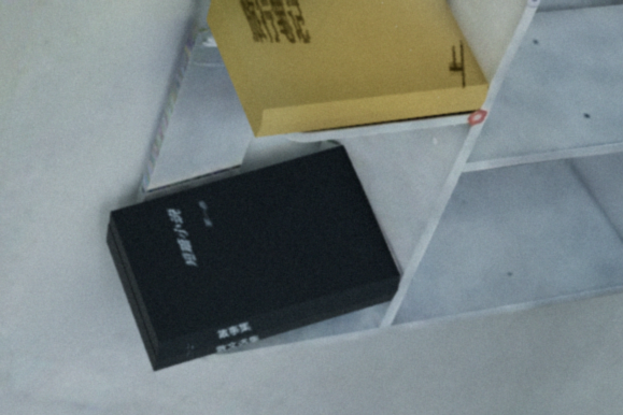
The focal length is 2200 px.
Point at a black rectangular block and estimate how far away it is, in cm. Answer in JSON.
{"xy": [224, 253], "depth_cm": 192.2}
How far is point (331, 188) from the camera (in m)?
1.974
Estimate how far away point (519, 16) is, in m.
1.736
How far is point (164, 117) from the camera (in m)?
1.905
